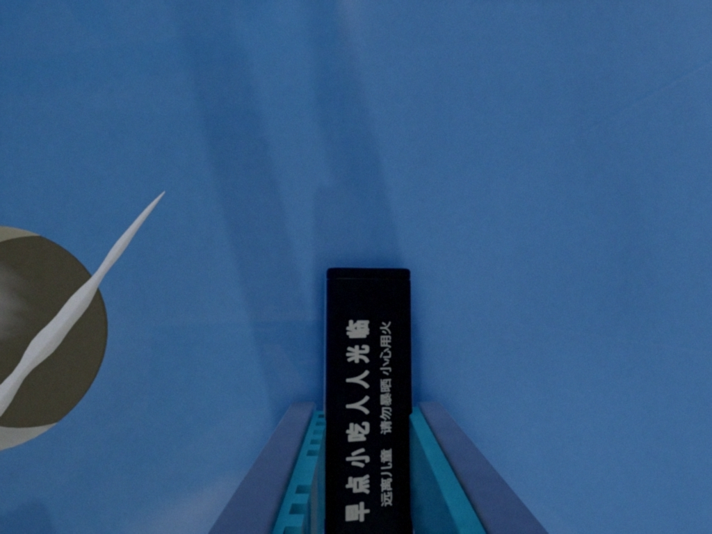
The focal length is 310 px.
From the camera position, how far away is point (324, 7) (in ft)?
0.283

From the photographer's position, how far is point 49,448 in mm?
67

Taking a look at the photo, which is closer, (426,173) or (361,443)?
(361,443)

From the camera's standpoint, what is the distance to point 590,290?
3.72 inches

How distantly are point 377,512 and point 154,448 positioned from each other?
2.06 inches

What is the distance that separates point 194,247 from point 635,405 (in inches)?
5.32

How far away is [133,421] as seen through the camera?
71 mm

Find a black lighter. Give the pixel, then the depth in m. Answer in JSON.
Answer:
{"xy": [356, 359], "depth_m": 0.068}

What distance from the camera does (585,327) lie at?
0.093 m

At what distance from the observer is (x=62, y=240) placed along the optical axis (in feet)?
0.232

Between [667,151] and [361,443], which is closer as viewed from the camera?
[361,443]

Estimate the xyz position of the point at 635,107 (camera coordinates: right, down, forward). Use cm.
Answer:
(9.3, -5.3, 10.3)

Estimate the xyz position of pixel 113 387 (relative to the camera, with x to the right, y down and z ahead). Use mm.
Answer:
(-55, 28, 70)

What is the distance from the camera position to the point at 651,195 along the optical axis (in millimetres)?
101

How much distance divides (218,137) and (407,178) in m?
0.051

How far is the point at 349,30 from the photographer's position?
0.087m

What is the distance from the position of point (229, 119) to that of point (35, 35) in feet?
0.154
